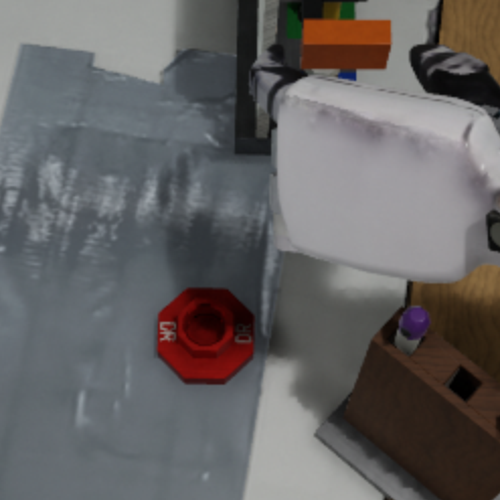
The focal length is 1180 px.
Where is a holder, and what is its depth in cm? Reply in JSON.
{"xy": [199, 332], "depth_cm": 69.6}
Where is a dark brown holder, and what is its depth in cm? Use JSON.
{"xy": [389, 428], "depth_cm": 62.0}
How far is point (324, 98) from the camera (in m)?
0.485
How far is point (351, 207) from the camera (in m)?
0.491
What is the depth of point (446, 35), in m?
0.762
